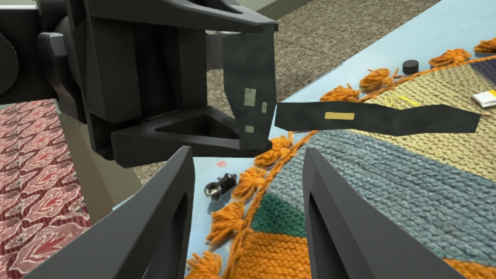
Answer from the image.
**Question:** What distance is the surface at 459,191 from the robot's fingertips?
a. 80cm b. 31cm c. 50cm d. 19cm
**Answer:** d

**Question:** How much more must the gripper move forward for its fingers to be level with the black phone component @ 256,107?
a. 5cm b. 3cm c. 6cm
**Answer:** b

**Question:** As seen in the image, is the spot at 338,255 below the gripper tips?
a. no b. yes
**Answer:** b

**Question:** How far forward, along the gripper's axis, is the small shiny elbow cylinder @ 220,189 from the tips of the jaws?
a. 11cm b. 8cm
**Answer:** a

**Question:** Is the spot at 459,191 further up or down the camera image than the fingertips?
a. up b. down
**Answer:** b

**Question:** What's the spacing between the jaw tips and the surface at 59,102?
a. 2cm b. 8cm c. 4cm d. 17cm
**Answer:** d

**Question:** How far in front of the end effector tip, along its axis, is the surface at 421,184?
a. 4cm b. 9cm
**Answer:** b

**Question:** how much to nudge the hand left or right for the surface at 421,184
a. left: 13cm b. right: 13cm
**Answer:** b

